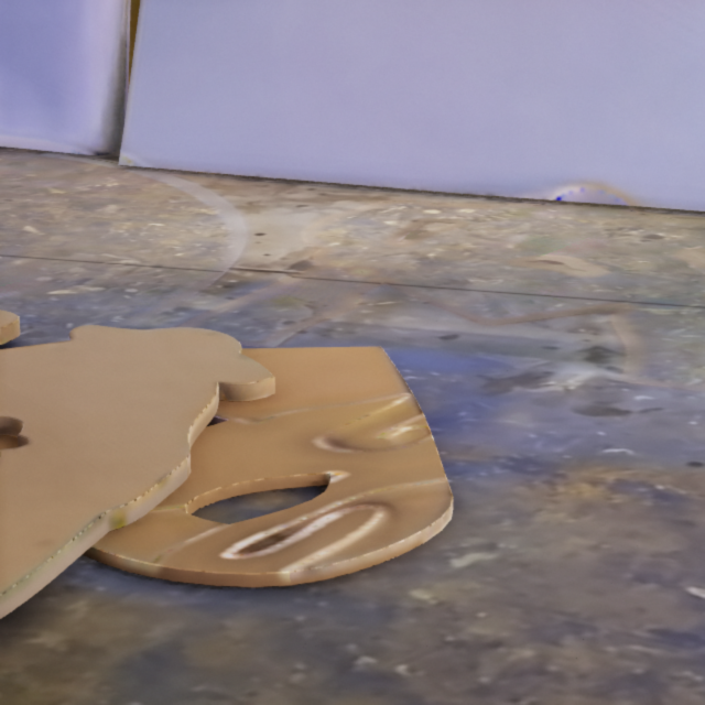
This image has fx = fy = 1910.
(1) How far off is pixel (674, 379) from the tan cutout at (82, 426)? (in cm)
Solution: 17.5 cm
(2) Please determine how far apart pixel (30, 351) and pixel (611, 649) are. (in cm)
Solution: 22.7 cm
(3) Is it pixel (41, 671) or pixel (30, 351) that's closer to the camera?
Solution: pixel (41, 671)
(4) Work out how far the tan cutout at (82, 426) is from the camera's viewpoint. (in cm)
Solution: 48.9 cm
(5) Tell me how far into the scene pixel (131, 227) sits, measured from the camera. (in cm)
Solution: 73.7 cm
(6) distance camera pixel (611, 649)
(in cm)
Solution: 38.7 cm
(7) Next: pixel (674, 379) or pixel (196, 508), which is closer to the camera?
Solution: pixel (196, 508)
